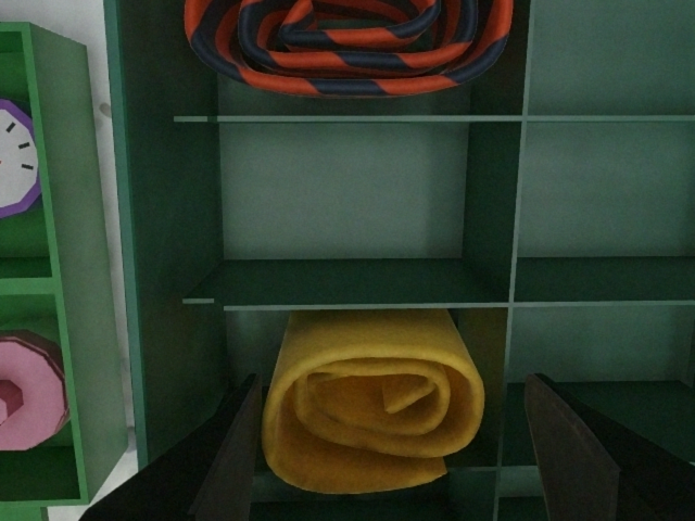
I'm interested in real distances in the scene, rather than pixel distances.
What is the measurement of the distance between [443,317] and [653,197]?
115mm

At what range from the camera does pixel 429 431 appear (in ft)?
0.635

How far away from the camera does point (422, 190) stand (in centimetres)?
23.9

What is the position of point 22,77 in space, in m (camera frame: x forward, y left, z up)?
(0.225, 0.131, 0.074)

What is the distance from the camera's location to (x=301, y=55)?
0.169 meters

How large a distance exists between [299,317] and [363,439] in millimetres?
49

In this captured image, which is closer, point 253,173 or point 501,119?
point 501,119

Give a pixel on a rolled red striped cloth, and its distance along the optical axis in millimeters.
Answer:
[365,56], 169 millimeters

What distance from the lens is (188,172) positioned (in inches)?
7.91

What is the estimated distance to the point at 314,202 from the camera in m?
0.239

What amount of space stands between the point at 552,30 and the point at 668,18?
0.157ft

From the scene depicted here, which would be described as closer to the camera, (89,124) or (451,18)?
(451,18)

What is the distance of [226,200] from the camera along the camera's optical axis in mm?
238

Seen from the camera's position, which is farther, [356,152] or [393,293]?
[356,152]

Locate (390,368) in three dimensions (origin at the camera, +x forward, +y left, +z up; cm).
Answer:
(18.0, -1.4, -3.5)

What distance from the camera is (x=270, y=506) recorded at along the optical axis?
0.264m

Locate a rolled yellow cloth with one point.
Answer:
(404, 371)

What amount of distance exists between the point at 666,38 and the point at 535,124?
62 mm

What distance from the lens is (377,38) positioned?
0.171 meters
